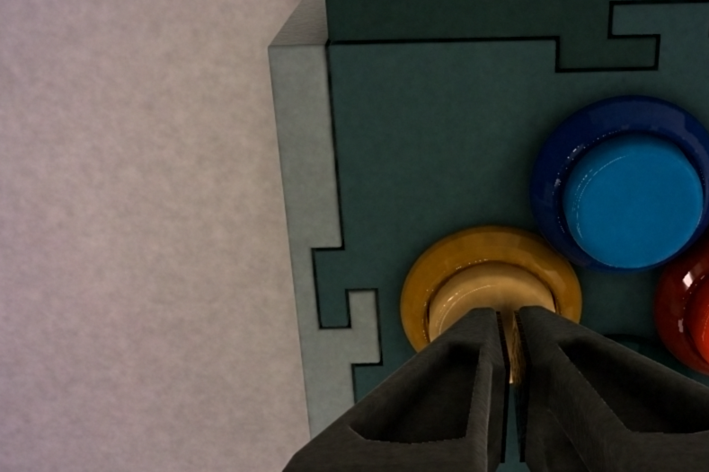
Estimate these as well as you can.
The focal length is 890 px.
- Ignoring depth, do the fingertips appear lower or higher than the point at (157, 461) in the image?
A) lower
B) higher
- B
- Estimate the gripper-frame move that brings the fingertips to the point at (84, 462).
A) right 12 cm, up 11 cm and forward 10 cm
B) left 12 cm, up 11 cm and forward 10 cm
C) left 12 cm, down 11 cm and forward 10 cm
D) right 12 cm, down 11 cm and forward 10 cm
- C
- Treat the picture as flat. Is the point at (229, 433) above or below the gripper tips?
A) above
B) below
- B
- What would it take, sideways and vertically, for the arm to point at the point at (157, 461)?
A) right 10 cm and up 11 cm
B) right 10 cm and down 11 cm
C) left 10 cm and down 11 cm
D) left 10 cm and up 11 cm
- C
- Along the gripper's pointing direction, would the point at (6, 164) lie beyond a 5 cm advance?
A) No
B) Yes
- B
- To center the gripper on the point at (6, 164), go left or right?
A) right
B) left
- B
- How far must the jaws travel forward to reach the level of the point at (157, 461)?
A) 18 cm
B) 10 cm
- B
